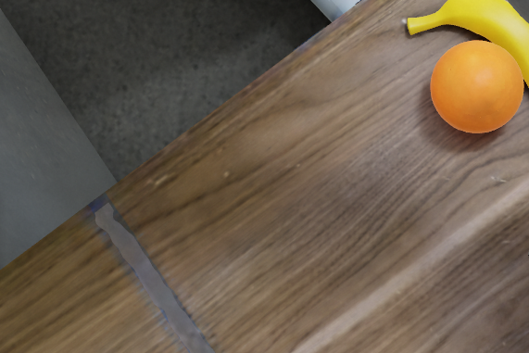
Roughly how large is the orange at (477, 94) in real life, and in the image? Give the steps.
Physical size ≈ 7.6 cm
Endpoints: (477, 40), (477, 133)
Apparent size = 133 − 40 = 93 px
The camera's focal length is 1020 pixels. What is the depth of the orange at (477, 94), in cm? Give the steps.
Distance = focal length × physical size / apparent size = 1020 × 7.6 / 93 = 83.4 cm
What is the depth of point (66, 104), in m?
1.84
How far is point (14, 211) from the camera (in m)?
1.35
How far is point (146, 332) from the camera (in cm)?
90.8
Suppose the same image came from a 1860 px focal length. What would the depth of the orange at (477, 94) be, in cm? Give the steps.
Distance = focal length × physical size / apparent size = 1860 × 7.6 / 93 = 152.0 cm
